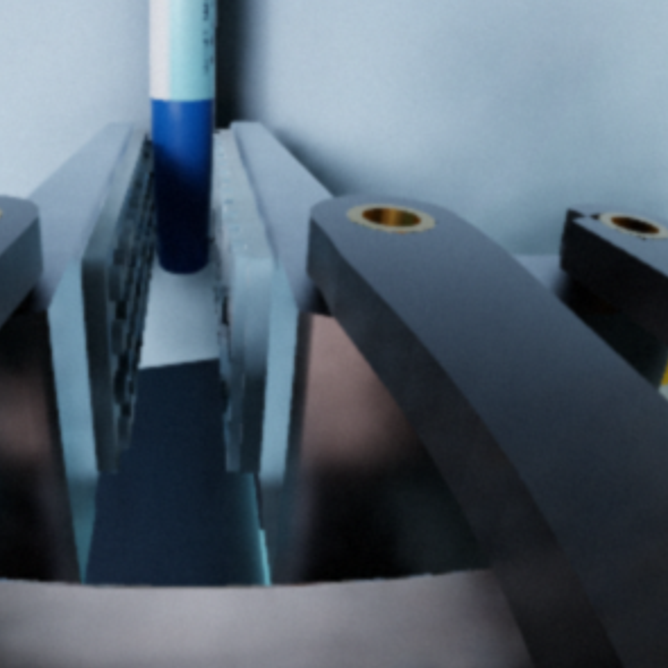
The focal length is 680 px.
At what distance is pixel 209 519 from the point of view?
0.378 meters

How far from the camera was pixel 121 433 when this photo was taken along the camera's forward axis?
61 mm

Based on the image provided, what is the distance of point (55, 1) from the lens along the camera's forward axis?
99 millimetres

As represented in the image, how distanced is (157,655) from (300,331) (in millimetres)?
25

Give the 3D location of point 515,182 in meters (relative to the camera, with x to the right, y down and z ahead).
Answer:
(0.037, -0.030, 0.133)

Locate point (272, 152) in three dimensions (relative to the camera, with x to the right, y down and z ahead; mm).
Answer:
(-8, -23, 86)

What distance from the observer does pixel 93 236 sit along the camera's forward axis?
5.6 cm

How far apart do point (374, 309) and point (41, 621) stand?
0.021 metres

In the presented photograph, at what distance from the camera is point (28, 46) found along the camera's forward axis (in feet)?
0.334

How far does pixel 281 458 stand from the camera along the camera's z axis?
0.049m

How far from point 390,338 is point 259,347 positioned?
2.6 cm

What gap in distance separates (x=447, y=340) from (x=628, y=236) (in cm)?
2.5

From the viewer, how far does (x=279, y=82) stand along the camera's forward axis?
4.51 inches

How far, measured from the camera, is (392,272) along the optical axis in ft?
0.119

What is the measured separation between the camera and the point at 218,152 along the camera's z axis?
88 mm

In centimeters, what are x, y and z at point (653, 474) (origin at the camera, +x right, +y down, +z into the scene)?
(1.1, 0.5, 2.2)

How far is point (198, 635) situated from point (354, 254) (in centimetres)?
2.3
